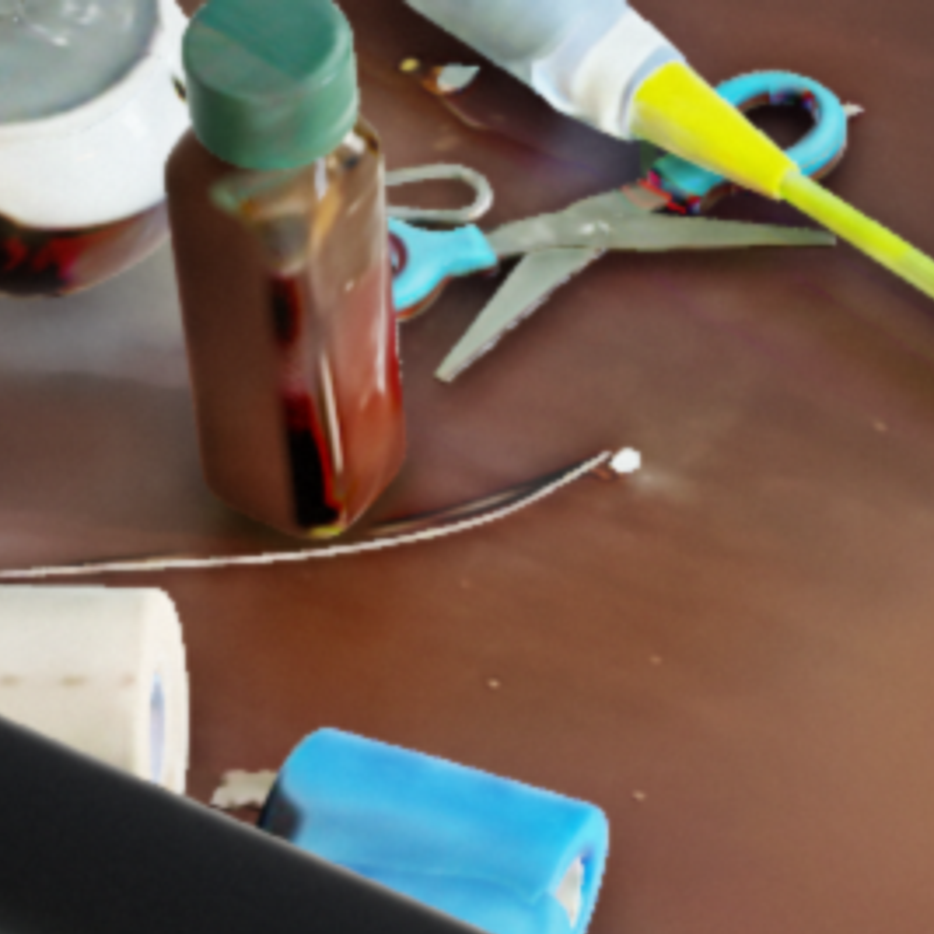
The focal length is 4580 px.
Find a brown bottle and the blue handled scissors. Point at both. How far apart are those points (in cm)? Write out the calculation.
Brown bottle: at (281, 442), depth ≈ 99.1 cm
Blue handled scissors: at (414, 250), depth ≈ 106.2 cm
Offset in the image plane ≈ 5.4 cm
Depth offset = 106.2 - 99.1 = 7.1 cm
Straight-line distance = sqrt(offset in the image plane^2 + depth offset^2) = sqrt(5.4^2 + 7.1^2) = 8.9 cm
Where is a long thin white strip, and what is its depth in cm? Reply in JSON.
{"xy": [624, 456], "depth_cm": 102.4}
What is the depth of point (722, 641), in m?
0.997
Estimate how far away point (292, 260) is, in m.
0.947
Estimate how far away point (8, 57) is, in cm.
102.9
